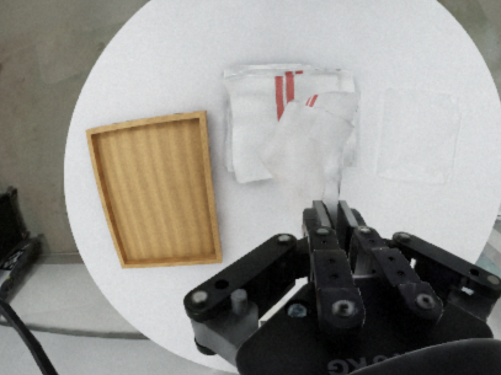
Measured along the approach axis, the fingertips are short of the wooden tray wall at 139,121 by 8.0 in.
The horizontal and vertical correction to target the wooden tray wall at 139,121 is 8.3 in to the left and 1.8 in up.
